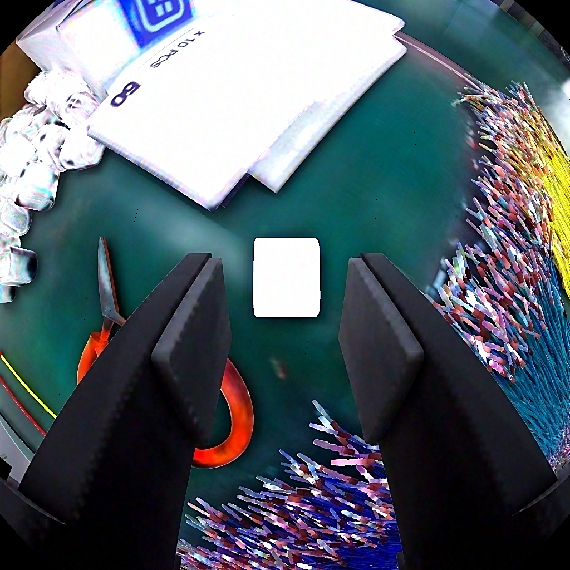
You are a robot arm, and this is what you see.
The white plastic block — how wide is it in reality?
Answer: approx. 0.023 m
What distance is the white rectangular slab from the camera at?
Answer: approx. 0.095 m
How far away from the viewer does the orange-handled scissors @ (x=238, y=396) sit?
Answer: approx. 0.093 m
